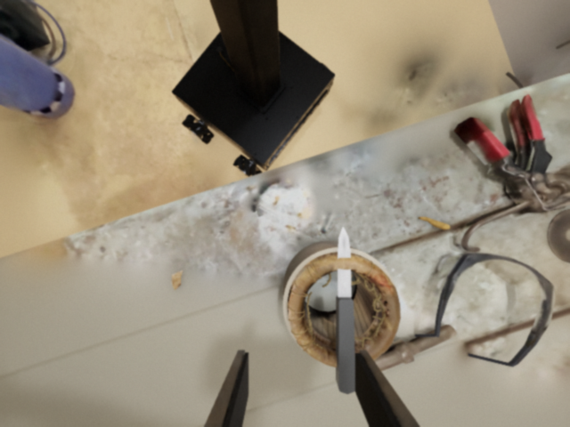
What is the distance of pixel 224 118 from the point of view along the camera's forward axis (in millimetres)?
885

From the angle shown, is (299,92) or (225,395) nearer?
(225,395)

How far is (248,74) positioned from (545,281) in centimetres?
90.7

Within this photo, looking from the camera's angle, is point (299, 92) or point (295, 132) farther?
point (295, 132)

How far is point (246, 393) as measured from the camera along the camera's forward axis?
10.1 cm

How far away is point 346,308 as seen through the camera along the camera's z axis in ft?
0.670

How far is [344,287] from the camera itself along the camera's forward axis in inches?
8.30

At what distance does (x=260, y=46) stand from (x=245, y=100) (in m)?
0.316

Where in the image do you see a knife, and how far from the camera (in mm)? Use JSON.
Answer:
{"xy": [344, 346], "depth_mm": 202}

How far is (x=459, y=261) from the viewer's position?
0.271 m

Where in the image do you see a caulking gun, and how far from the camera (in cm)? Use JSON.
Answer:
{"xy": [535, 188], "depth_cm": 28.0}

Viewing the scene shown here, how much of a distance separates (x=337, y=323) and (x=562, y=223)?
0.428 metres

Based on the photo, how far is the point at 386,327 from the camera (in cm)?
21.2

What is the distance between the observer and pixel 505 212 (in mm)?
282

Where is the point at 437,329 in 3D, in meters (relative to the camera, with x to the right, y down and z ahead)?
(0.219, 0.167, 0.270)

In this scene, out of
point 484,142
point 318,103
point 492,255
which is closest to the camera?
point 492,255

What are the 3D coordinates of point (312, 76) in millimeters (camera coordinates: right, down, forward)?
(128, -644, 887)

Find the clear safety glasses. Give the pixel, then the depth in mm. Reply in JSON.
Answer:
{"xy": [524, 277], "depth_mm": 289}

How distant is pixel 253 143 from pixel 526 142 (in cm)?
81.9

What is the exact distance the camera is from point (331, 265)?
0.210 meters
